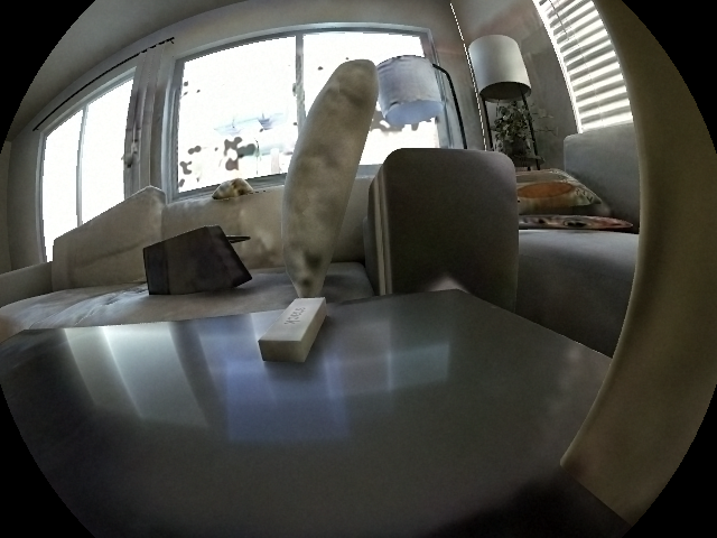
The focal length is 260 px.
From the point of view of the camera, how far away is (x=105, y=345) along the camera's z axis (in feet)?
0.458

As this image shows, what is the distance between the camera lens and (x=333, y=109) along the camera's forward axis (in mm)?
271

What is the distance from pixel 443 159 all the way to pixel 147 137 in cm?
196.7

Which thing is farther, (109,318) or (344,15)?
(344,15)

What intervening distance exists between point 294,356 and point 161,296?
0.466 metres

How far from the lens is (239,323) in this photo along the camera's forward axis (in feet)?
0.642

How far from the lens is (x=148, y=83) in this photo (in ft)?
3.509

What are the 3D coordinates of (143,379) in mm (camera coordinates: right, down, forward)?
(-126, 65, 106)

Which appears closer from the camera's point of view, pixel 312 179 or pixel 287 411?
pixel 287 411

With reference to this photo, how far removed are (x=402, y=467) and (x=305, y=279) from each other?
24.8 centimetres

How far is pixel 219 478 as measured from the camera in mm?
56

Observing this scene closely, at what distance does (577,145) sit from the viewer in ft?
2.052

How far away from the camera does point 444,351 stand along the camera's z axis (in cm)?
13.3

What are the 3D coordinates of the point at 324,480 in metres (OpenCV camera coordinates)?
(-0.010, 0.065, 0.060)

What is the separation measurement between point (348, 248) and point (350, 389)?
0.734m

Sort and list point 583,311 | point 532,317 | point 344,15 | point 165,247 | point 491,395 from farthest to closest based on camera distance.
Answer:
point 344,15, point 165,247, point 532,317, point 583,311, point 491,395

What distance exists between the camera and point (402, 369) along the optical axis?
121 millimetres

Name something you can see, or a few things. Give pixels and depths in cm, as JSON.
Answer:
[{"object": "patterned cushion", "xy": [552, 185], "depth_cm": 55.9}, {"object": "dark grey case", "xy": [207, 250], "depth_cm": 39.6}, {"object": "small white box", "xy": [289, 344], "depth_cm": 13.1}, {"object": "potted plant", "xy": [517, 142], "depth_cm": 91.1}, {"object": "flat multicoloured cushion", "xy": [550, 219], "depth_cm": 44.2}, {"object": "arc lamp", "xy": [397, 76], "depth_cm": 94.8}]
